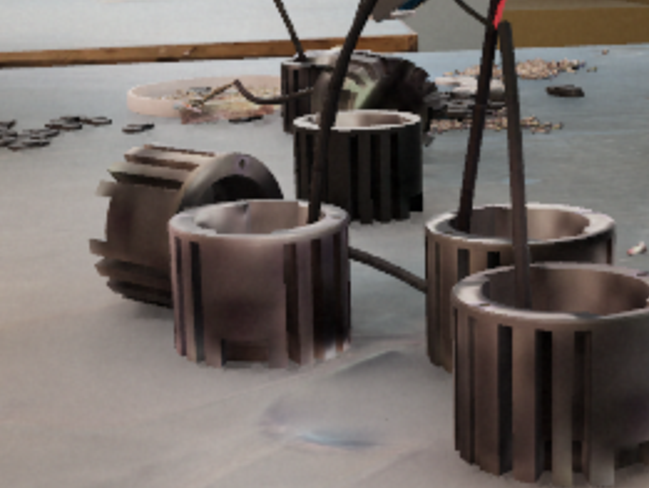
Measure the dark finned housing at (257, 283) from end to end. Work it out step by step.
Actual span ~ 4.9 cm
Endpoints: (171, 286), (350, 281)
Span in pixels = sqrt((350 - 171)**2 + (286 - 281)**2) = 179 px
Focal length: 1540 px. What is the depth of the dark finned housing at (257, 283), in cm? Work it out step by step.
Distance from the camera = focal length * actual span / span in pixels = 1540 * 4.9 / 179 = 42.2 cm
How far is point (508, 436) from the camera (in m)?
0.34
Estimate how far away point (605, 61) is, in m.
1.08
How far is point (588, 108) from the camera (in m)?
0.86
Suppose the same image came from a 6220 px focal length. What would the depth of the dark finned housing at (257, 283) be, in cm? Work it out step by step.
Distance from the camera = focal length * actual span / span in pixels = 6220 * 4.9 / 179 = 170.3 cm
